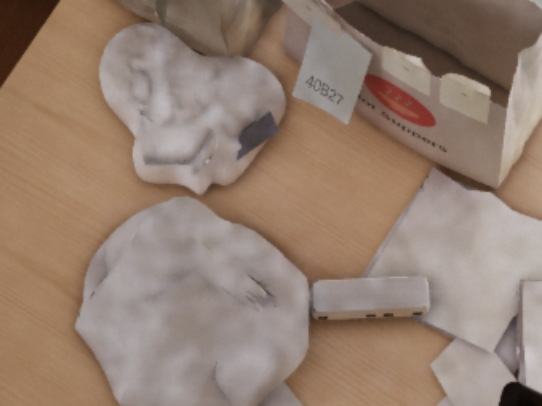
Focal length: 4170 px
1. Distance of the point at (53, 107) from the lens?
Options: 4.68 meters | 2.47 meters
4.68 meters
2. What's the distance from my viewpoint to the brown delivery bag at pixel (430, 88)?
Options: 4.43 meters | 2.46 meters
4.43 meters
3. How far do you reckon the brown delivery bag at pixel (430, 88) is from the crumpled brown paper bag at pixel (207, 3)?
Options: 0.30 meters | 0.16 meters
0.30 meters
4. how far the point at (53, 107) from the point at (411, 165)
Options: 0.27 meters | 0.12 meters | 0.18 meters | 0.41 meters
0.41 meters
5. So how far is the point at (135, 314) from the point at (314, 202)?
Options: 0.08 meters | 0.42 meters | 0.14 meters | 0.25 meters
0.25 meters
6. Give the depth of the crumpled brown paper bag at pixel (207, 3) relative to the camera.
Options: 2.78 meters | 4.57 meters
4.57 meters
